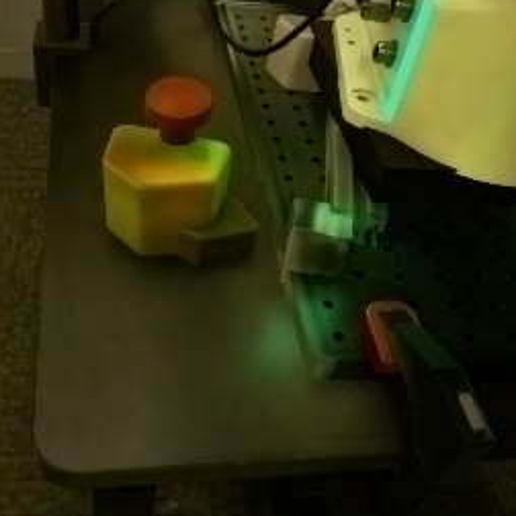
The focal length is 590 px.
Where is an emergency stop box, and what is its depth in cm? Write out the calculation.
Position in the image: (152, 168)
Edge pixels: (106, 203), (231, 159)
Span in pixels = √((231 − 106)² + (203 − 159)²) = 133 px
True span ≈ 8.0 cm
Distance = focal length × true span ÷ span in pixels = 590 × 8.0 ÷ 133 = 35.5 cm
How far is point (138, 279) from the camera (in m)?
0.360
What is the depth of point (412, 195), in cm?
37.0
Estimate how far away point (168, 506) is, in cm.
110.6
